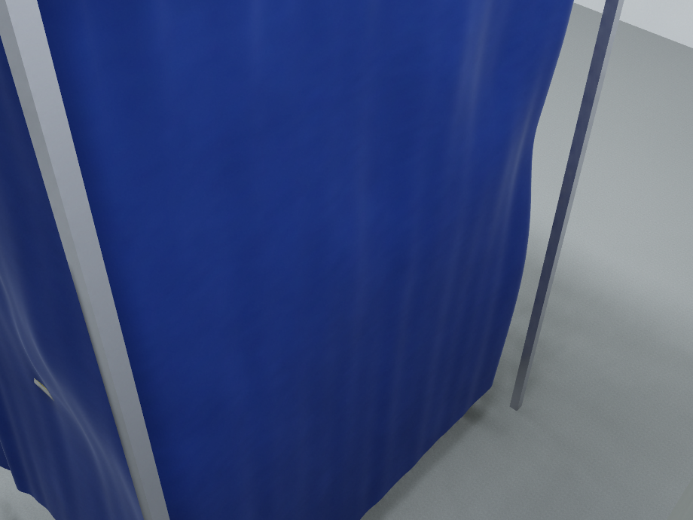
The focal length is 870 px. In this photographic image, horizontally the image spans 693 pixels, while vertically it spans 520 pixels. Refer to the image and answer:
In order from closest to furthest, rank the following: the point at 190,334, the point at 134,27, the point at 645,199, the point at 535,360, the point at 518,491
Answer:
the point at 134,27 < the point at 190,334 < the point at 518,491 < the point at 535,360 < the point at 645,199

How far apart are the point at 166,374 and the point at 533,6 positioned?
855mm

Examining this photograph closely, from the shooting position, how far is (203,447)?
132.4 centimetres

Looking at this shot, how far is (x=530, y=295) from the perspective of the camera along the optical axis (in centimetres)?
279.5

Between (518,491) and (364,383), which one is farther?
(518,491)

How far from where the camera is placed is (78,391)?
50.13 inches

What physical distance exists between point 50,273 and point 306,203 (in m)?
0.358

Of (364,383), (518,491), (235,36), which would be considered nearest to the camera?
(235,36)

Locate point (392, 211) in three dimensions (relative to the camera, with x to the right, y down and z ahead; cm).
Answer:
(7.6, -8.1, 144.1)

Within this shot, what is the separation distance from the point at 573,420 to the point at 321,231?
1.427 metres

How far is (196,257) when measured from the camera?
111.2cm

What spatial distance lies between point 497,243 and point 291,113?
840 millimetres

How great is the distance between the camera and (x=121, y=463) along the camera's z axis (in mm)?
1334

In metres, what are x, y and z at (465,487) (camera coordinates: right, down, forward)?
(0.315, 0.602, 2.292)

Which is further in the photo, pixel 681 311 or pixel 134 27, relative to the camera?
pixel 681 311

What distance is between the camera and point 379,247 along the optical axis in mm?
1462

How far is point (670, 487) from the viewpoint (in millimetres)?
2296

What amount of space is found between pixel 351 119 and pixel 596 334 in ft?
5.572

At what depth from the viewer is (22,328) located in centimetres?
137.5

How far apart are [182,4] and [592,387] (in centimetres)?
197.1

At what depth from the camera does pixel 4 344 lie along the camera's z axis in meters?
1.617

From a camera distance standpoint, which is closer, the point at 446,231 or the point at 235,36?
the point at 235,36

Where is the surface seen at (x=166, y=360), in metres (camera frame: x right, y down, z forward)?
(-0.240, 0.134, 1.164)
